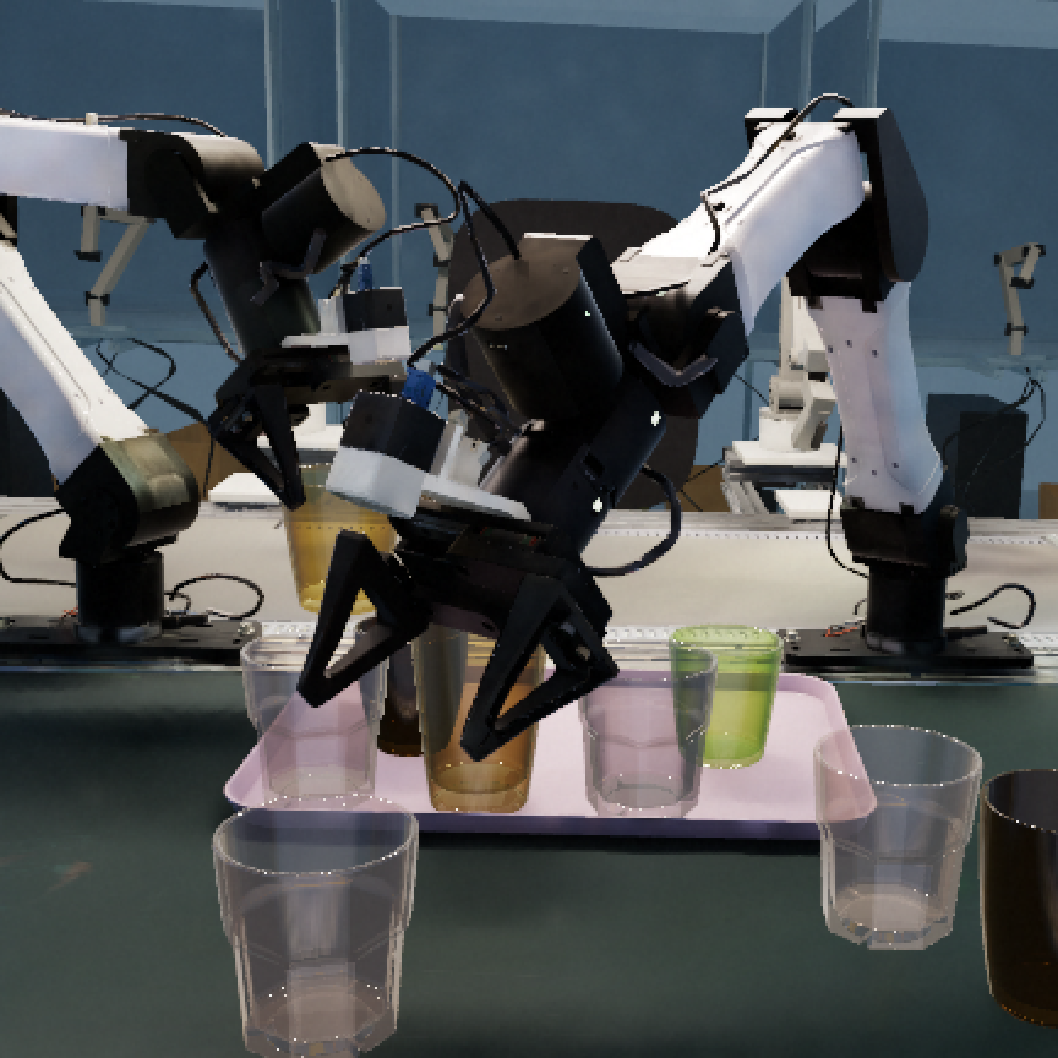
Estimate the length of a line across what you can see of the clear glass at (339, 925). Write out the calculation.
Real span ~ 7.3 cm
Edges: (222, 925), (406, 925)
Span in pixels = 406 - 222 = 184 px
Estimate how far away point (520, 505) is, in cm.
65.4
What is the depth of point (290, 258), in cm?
98.1
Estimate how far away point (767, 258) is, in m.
0.82
